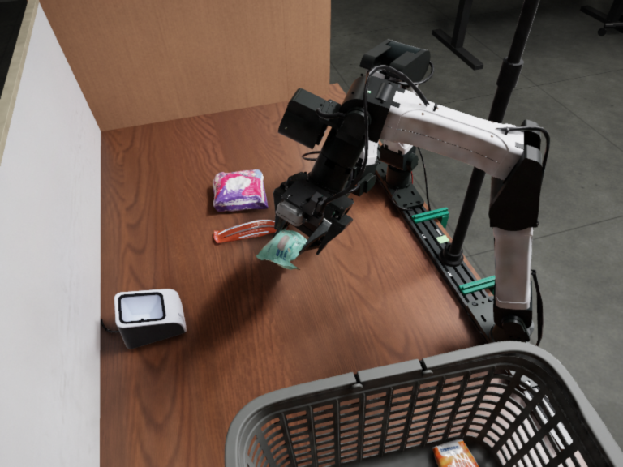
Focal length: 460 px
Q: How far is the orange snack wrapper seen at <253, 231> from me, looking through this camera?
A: 1139 mm
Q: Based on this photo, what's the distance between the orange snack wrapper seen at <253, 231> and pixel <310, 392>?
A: 620 mm
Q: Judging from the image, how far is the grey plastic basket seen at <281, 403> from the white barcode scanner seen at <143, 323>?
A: 429 mm
